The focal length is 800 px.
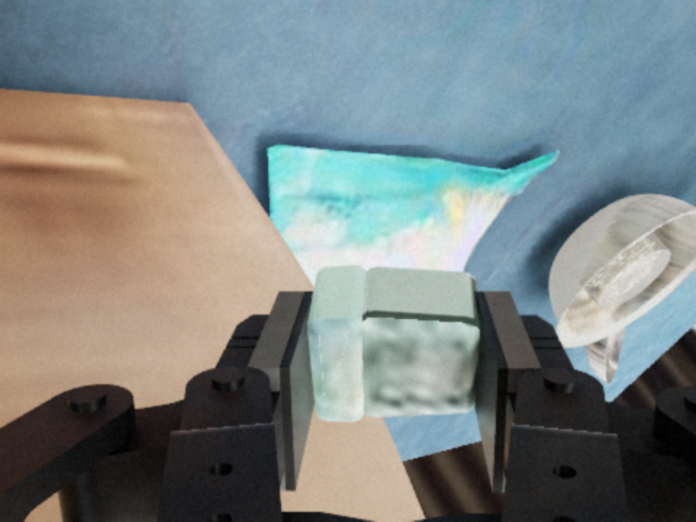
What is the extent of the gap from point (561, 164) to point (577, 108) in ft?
0.144

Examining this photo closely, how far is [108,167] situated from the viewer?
238 millimetres

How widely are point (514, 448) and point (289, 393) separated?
4.5 cm

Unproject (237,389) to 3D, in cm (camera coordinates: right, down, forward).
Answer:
(-1.6, 1.8, 11.4)

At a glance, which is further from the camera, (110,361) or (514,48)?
(514,48)

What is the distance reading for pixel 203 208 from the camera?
24.5 centimetres

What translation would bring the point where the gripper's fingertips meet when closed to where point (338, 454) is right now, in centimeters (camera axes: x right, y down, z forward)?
(-1.1, 3.2, 4.7)

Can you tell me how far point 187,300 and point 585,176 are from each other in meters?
0.317

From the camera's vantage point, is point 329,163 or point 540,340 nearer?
point 540,340

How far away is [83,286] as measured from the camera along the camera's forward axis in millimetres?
201

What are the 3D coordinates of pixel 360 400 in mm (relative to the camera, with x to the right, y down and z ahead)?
(2, 27, 152)

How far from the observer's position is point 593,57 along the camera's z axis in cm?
37.9

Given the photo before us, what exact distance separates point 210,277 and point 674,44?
0.298 metres

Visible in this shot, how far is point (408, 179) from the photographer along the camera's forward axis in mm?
356

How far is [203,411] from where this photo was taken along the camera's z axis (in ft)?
0.355

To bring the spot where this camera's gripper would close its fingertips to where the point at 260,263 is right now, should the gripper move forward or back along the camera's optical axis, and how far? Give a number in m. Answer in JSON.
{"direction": "forward", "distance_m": 0.086}

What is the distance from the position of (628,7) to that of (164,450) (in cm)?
32.9

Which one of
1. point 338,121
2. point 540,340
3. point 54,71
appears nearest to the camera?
point 540,340

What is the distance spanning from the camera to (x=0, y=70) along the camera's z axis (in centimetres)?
23.8

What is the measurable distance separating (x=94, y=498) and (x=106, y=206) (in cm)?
13.0

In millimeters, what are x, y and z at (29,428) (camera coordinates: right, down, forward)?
(-41, 22, 105)

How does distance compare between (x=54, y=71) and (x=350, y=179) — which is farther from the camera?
(x=350, y=179)

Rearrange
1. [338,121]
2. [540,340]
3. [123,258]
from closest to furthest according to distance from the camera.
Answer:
1. [540,340]
2. [123,258]
3. [338,121]

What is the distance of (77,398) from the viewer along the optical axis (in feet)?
0.359

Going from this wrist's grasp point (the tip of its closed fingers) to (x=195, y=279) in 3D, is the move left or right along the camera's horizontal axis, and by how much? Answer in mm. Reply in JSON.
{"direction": "left", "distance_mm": 51}

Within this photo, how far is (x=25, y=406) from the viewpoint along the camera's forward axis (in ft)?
0.556

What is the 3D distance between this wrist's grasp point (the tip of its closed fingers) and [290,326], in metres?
0.026
